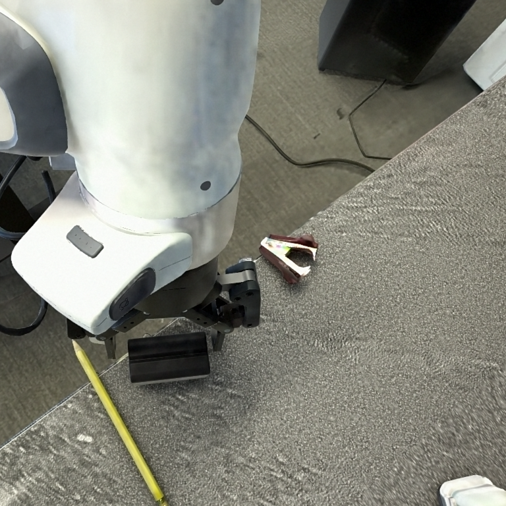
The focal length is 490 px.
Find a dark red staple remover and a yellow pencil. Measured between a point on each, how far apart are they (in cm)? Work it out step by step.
Dark red staple remover: pixel (306, 242), depth ≈ 50.4 cm
Yellow pencil: pixel (147, 476), depth ≈ 44.9 cm
Offset across the image ≈ 26.7 cm
Depth offset = 50.4 - 44.9 = 5.5 cm
Distance = √(offset across the image² + depth offset²) = √(26.7² + 5.5²) = 27.3 cm
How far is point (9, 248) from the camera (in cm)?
131.4
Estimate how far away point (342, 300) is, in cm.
51.8
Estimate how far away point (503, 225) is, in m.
0.557
